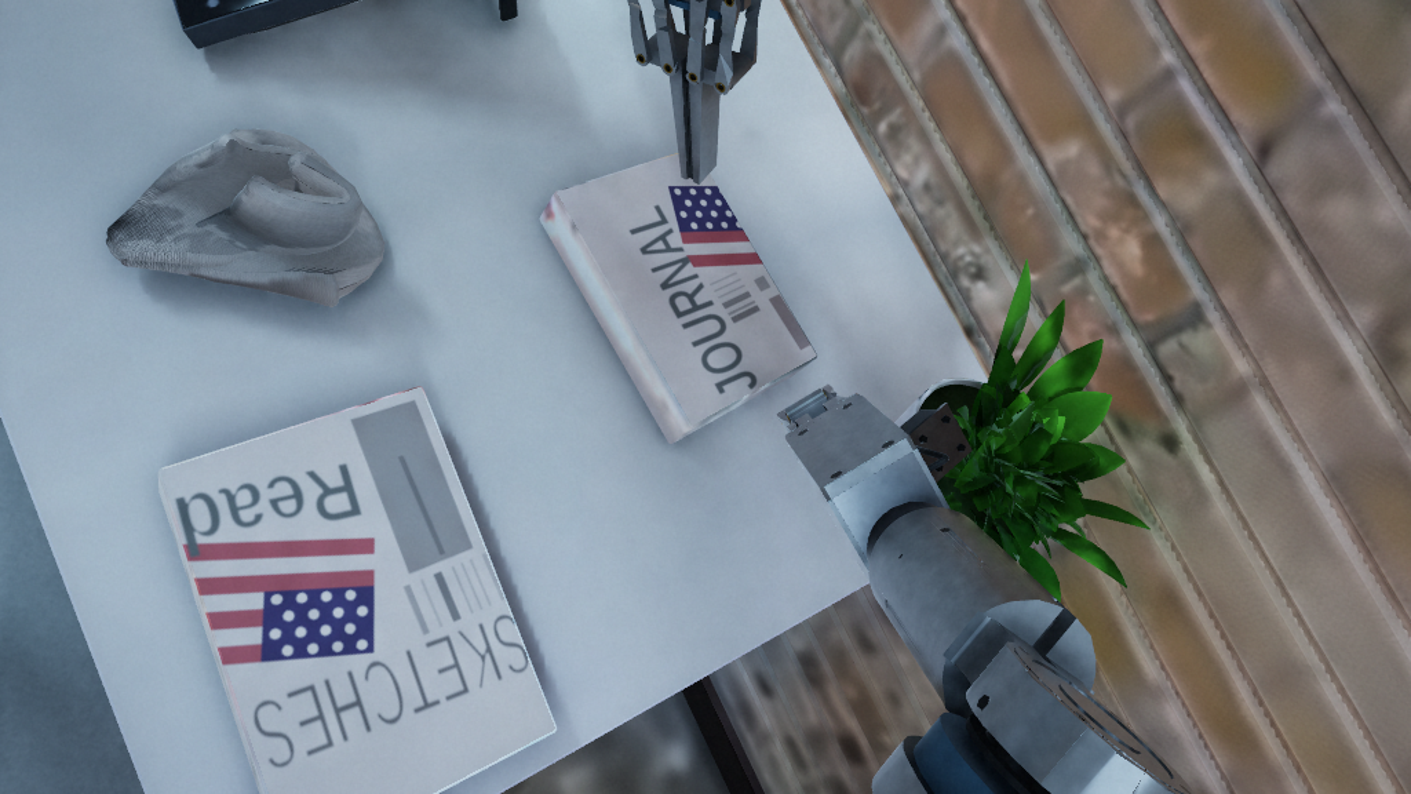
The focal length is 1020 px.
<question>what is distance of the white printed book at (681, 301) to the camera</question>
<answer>25 inches</answer>
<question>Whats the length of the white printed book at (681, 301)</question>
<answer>7 inches</answer>
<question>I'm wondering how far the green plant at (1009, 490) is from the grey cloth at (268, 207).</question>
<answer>17 inches</answer>
